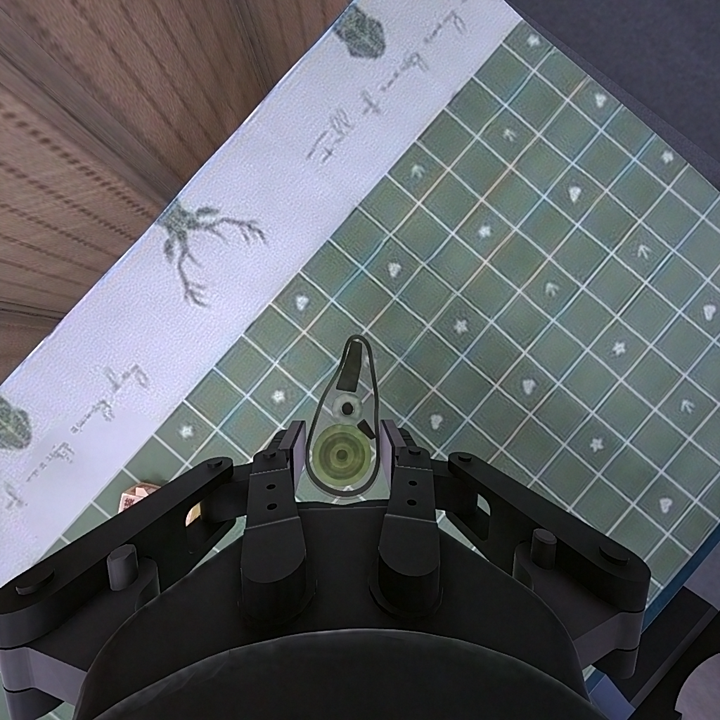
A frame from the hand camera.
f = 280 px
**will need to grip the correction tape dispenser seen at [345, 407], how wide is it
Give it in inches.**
Somewhere near 1.4 in.

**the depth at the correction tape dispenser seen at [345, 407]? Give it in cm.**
The correction tape dispenser seen at [345, 407] sits about 15.1 cm away.

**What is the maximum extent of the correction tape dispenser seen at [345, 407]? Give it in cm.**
That's around 7.9 cm.

